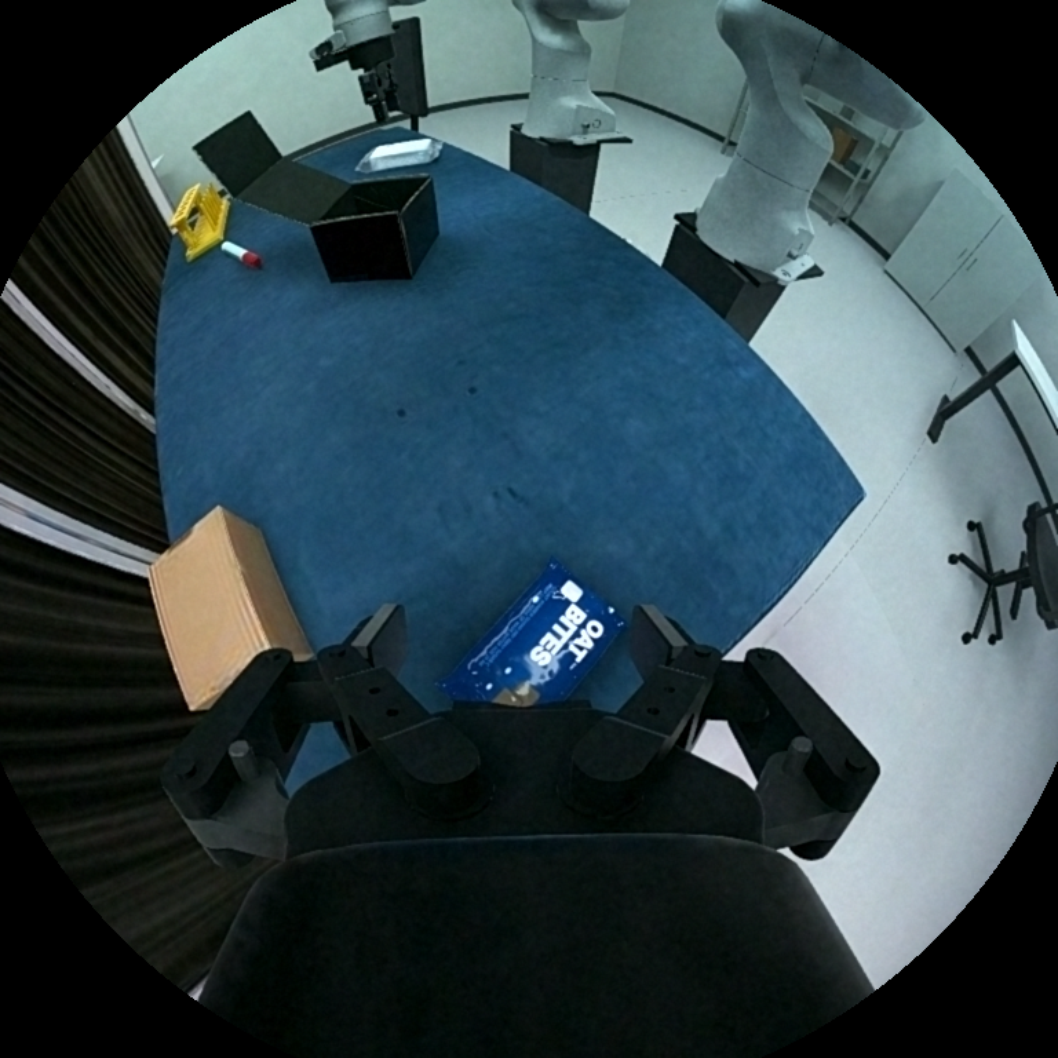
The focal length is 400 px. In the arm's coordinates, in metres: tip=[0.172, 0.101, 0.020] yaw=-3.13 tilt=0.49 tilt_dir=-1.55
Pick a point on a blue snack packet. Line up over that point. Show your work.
Blue snack packet: at (551, 619)
Spot straight below the gripper: (517, 632)
Gap right in the picture ≈ 0.021 m
Gap up in the picture ≈ 0.008 m
Picture right, in the arm's axes = (cos(yaw), sin(yaw)) = (cos(-3.13), sin(-3.13)) = (-1.000, -0.012)
Picture up, in the arm's axes = (-sin(yaw), cos(yaw)) = (0.012, -1.000)
Move = gap right × picture right + gap up × picture up = 0.021 × (-1.000, -0.012) + 0.008 × (0.012, -1.000) = (-0.021, -0.008) m
New position = tip + move = (0.172, 0.101) + (-0.021, -0.008) = (0.151, 0.093) m
Distance to move = √((-0.021)² + (-0.008)²) = 0.022 m
Lined up before the move (within 0.02 m)? 0.022 ≥ 0.02, so no
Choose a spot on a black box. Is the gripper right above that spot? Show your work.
Black box: at (374, 244)
Spot straight below the gripper: (517, 632)
Gap right in the picture ≈ -0.149 m
Gap up in the picture ≈ 0.352 m
Picture right, in the arm's axes = (cos(yaw), sin(yaw)) = (cos(-3.13), sin(-3.13)) = (-1.000, -0.012)
Picture up, in the arm's axes = (-sin(yaw), cos(yaw)) = (0.012, -1.000)
Move = gap right × picture right + gap up × picture up = -0.149 × (-1.000, -0.012) + 0.352 × (0.012, -1.000) = (0.153, -0.350) m
New position = tip + move = (0.172, 0.101) + (0.153, -0.350) = (0.325, -0.249) m
Distance to move = √(0.153² + (-0.350)²) = 0.382 m
Lined up (within 0.02 m)? 0.382 ≥ 0.02, so no
